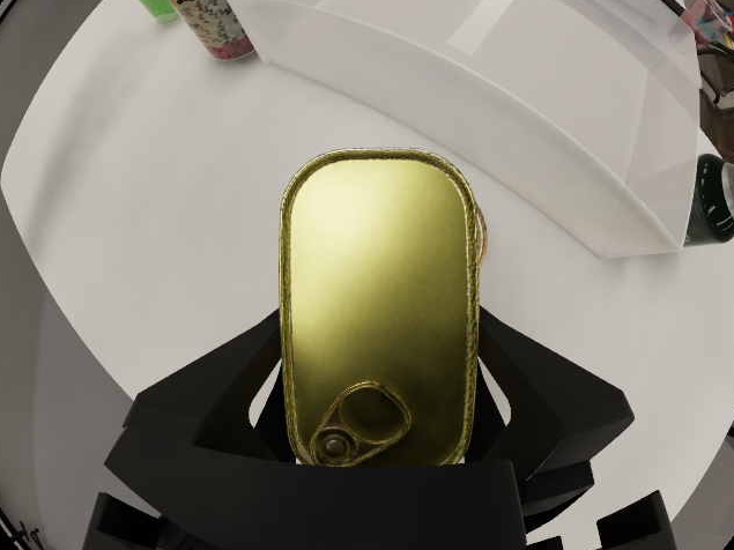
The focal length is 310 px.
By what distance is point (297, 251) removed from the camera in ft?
0.28

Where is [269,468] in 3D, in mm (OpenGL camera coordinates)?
(-14, -29, -39)

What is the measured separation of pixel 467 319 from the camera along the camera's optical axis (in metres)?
0.09

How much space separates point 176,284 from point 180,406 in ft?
0.69

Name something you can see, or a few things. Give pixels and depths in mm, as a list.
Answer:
- white bin [503,69]: 203 mm
- gold lidded rectangular can [388,377]: 86 mm

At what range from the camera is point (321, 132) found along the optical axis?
0.21 meters

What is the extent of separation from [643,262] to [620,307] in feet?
0.16

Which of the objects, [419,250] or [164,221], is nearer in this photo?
[419,250]

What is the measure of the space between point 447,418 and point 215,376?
66mm

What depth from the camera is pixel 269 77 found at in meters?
0.22

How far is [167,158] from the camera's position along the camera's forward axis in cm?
22.0

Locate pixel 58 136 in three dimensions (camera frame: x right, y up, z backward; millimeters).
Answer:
(-403, 174, -233)

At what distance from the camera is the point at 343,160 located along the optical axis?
86mm

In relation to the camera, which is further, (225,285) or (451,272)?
(225,285)

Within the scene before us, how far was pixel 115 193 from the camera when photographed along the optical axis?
0.734ft

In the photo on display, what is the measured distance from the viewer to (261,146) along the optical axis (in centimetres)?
21.5

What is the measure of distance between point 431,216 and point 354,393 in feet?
0.18
